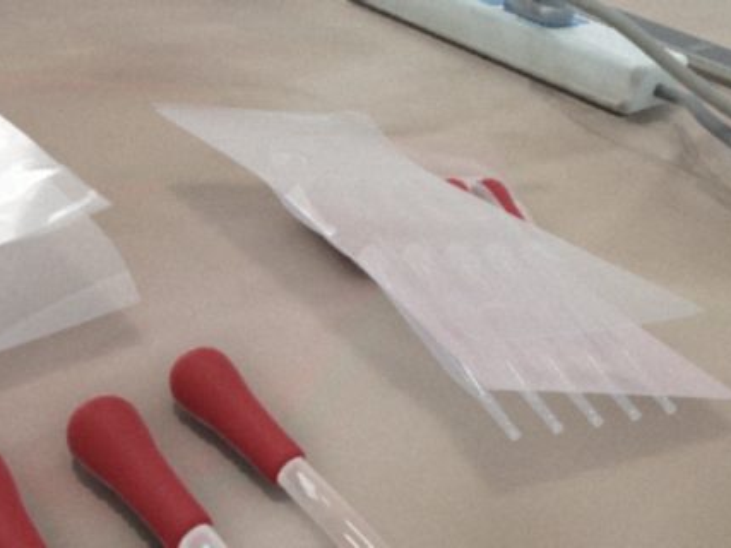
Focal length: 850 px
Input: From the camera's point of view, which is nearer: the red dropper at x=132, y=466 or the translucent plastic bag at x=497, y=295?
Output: the red dropper
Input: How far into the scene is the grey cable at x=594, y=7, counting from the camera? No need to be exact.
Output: 41 centimeters
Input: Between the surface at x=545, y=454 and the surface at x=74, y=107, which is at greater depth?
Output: the surface at x=74, y=107
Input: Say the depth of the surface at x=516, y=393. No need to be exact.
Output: 23 centimeters
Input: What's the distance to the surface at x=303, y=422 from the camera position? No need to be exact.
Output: 20 centimeters
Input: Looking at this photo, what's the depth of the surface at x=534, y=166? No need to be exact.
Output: 37 centimeters
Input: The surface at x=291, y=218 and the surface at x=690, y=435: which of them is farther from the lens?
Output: the surface at x=291, y=218
